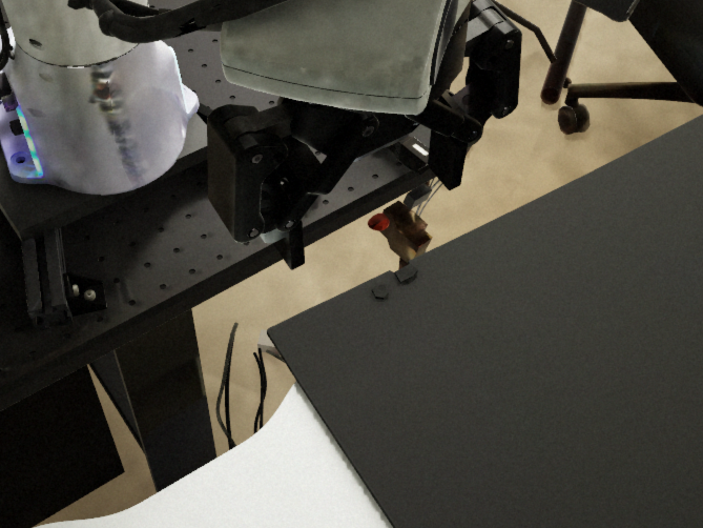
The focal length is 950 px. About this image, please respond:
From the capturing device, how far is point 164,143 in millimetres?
873

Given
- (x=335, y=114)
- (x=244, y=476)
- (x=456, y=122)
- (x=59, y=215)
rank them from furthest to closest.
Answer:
1. (x=59, y=215)
2. (x=244, y=476)
3. (x=456, y=122)
4. (x=335, y=114)

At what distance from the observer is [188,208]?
91.9cm

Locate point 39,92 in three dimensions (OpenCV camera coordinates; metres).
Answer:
(-0.259, -0.143, 0.799)

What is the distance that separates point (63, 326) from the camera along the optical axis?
0.837m

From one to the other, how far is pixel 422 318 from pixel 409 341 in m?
0.029

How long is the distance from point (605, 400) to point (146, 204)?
1.529ft

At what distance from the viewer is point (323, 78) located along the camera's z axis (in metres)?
0.276

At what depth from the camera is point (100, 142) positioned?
2.721 ft

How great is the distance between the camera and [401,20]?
0.275m

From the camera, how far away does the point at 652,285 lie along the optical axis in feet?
3.000

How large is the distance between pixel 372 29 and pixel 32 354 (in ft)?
2.063

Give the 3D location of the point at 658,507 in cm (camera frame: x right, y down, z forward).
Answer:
(25.4, 20.2, 77.9)

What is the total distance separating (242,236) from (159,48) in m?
0.488

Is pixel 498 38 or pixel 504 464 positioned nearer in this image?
pixel 498 38

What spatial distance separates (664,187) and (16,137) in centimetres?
65.3

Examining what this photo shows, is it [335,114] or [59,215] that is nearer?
[335,114]

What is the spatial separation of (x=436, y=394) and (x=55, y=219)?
37.0cm

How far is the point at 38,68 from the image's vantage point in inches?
30.53

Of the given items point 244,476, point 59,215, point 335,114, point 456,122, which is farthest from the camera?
point 59,215

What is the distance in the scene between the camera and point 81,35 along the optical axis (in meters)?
0.739

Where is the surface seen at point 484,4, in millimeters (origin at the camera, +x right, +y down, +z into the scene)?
(59, -115, 413)

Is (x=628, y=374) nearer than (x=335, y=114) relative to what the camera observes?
No
